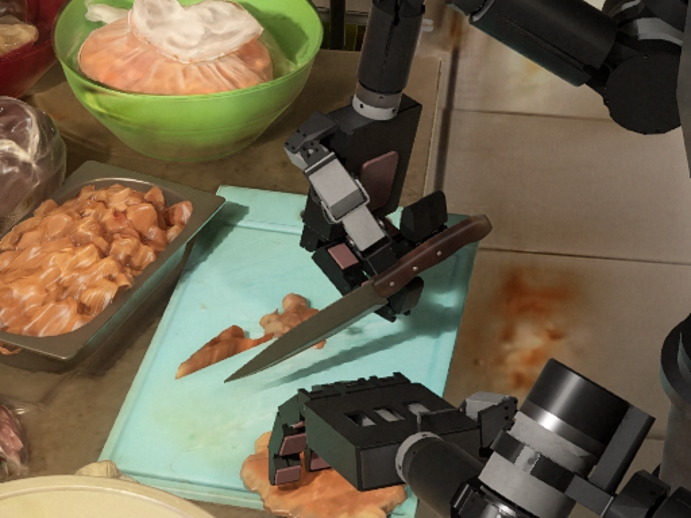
Does the raw meat slice at <204, 356> sit beyond the 2.6 meters mark from the camera? Reply YES or NO. -> NO
Can you tell how far the brown handled knife at <474, 231> is from the camera? -> 1.9 meters
Looking at this photo, what's the depth of the spot at <502, 513>? -> 1.3 meters
How much distance separates the camera from the diced meat at <143, 223>? -> 2.0 meters
The metal tray at <53, 356> to the diced meat at <143, 223>, how far? -> 0.2 meters
How far away from the viewer does the metal tray at <53, 356> sit? -> 1.9 meters
